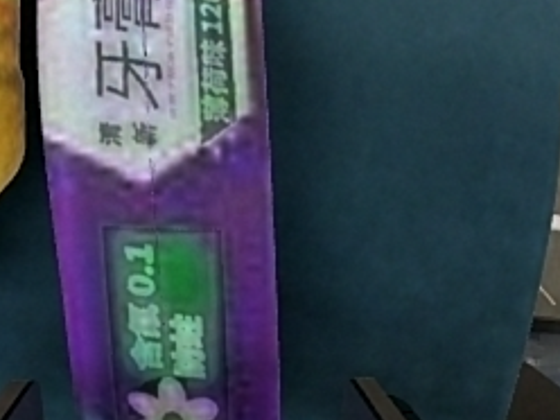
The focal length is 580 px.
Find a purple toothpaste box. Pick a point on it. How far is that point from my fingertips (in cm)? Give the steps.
Where the fingertips would meet: at (192, 409), depth ≈ 15.0 cm
Purple toothpaste box: at (138, 150), depth ≈ 12.7 cm
Forward = object depth - fingertip depth = 12.7 - 15.0 = -2.3 cm
Right of the fingertips ≈ -1.2 cm
Down from the fingertips ≈ -6.3 cm
Straight-line distance = √(forward² + right² + down²) = √((-2.3)² + (-1.2)² + (-6.3)²) = 6.8 cm
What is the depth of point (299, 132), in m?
0.165
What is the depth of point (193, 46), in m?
0.121
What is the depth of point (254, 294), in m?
0.135
